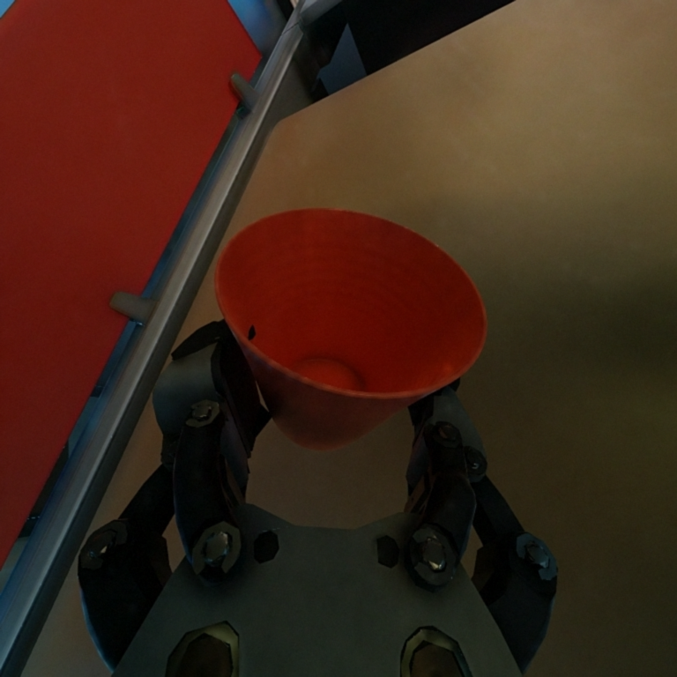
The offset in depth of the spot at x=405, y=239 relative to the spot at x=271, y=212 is -46.0 centimeters.
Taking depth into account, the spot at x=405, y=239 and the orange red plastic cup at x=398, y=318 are 3.4 centimeters apart.
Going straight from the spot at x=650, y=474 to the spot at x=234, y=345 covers 27.9 centimeters.
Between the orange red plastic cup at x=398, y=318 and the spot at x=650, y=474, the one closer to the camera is the orange red plastic cup at x=398, y=318.
